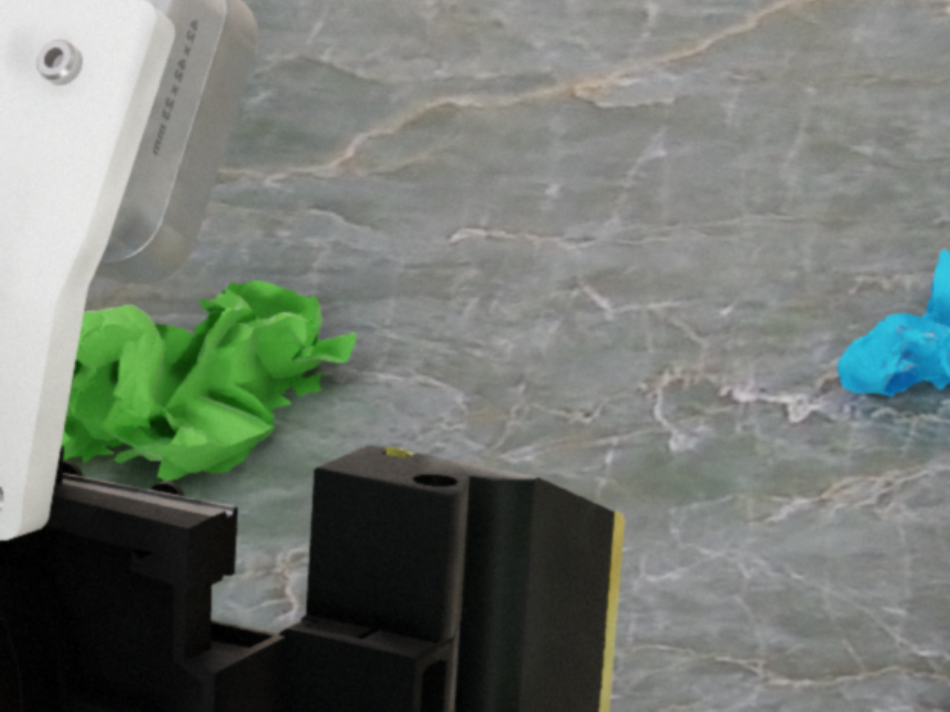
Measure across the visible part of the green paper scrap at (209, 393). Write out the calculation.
True size ~ 3.1 cm
Edges: (199, 324), (221, 472)
Size in pixels = sqrt((221 - 199)**2 + (472 - 324)**2) = 150 px
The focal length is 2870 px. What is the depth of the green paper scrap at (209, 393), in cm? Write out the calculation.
Distance from the camera = focal length * true size / size in pixels = 2870 * 3.1 / 150 = 59.3 cm
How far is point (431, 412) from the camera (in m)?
0.603
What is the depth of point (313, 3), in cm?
76.1
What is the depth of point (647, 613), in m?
0.540
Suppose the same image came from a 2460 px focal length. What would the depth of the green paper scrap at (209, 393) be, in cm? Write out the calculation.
Distance from the camera = focal length * true size / size in pixels = 2460 * 3.1 / 150 = 50.8 cm
